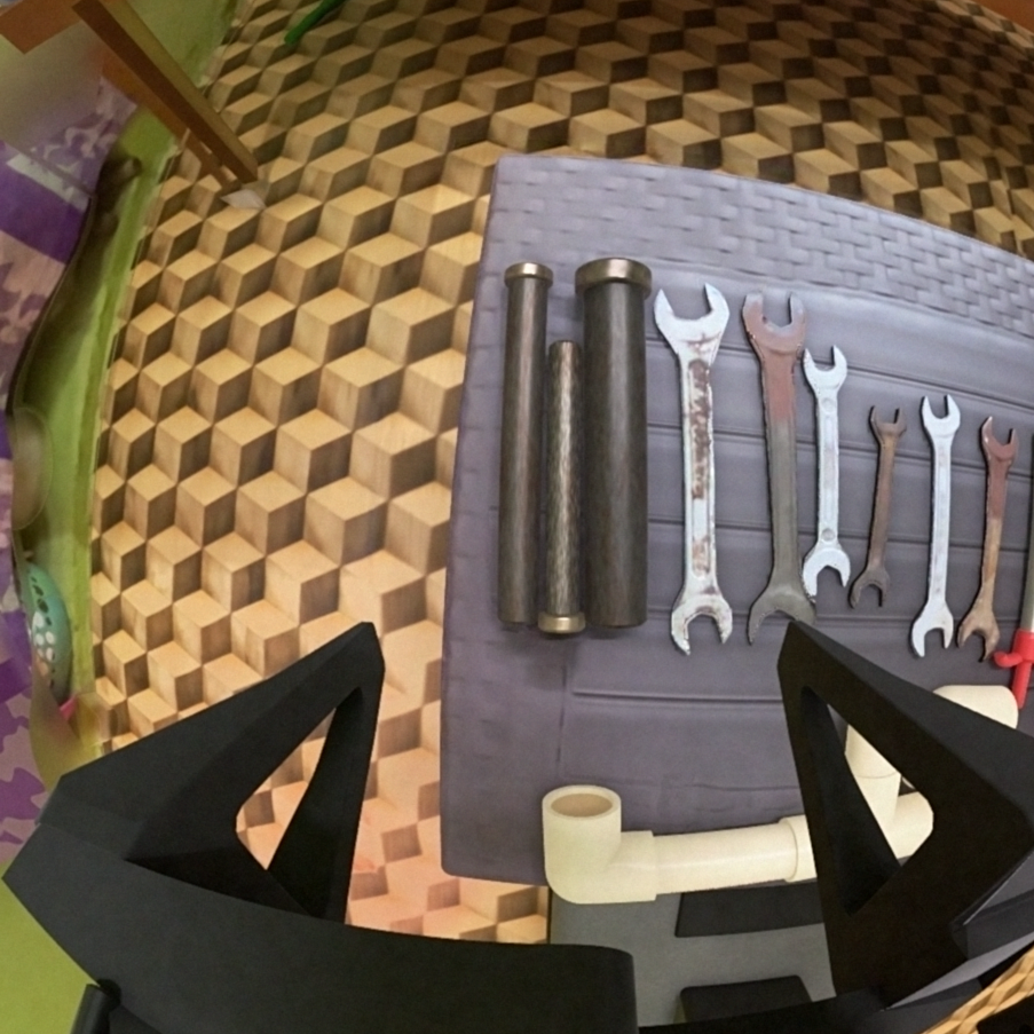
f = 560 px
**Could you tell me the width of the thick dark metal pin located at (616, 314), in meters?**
0.029m

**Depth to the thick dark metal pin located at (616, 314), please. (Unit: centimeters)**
24.9cm

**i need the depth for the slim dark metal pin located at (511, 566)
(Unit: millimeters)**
260mm

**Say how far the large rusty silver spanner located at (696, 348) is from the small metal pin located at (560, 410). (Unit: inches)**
3.1in

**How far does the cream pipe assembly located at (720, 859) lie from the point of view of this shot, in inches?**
9.8in

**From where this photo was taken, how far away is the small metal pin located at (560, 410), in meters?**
0.264m

